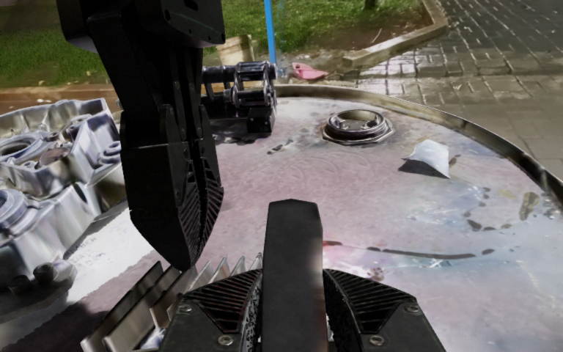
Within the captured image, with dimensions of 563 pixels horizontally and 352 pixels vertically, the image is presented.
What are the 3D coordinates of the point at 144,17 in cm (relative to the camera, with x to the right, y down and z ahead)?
(-6.3, -7.2, 20.3)

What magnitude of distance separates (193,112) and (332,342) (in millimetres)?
143

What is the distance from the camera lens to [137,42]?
21.0cm

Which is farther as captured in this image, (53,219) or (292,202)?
(53,219)

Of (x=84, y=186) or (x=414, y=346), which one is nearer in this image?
(x=414, y=346)

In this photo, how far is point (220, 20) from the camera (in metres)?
0.27

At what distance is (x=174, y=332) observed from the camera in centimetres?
13.8

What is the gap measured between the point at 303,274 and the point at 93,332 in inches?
4.91

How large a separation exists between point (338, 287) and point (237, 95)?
364mm

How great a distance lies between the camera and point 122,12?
0.20 meters

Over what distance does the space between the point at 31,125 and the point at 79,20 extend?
12.09 inches

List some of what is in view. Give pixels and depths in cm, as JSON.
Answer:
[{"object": "engine mount bracket", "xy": [264, 109], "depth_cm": 53.1}, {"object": "drum bung flange", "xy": [368, 138], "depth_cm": 47.2}]

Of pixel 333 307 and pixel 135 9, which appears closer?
pixel 333 307

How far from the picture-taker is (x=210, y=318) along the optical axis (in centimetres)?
14.7

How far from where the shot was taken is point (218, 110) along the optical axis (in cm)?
55.4

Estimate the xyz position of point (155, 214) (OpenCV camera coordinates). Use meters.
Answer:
(-0.064, 0.020, 0.225)

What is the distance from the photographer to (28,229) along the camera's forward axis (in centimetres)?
30.7

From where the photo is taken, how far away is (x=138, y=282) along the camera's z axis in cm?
26.6
